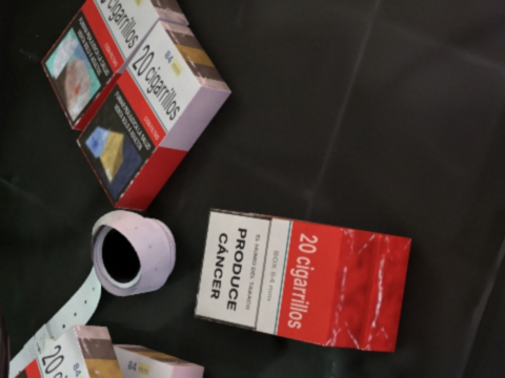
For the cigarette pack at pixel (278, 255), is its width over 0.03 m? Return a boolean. True
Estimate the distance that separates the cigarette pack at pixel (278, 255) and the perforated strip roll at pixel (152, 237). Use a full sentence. The distance from the cigarette pack at pixel (278, 255) to the perforated strip roll at pixel (152, 237) is 0.121 m.
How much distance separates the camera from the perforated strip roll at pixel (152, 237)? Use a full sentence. The camera sees the perforated strip roll at pixel (152, 237) at a depth of 0.867 m.
